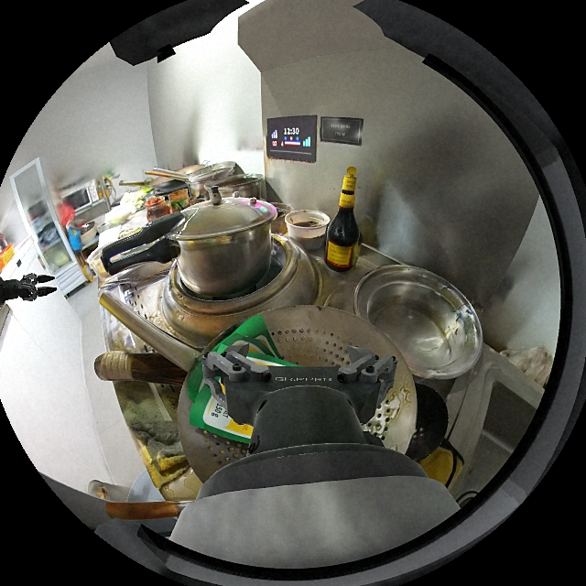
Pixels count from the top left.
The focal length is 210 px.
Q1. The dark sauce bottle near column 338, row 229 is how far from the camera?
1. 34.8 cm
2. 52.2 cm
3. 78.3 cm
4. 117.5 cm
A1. 2

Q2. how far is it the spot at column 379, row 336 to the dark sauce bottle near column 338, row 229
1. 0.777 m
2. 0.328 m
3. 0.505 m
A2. 2

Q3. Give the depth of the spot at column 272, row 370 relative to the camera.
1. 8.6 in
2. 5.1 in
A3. 2

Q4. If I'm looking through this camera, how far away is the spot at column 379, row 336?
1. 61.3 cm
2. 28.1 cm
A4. 2

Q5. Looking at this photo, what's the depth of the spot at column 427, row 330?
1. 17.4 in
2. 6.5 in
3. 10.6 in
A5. 1

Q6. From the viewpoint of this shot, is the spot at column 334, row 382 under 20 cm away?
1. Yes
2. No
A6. 1

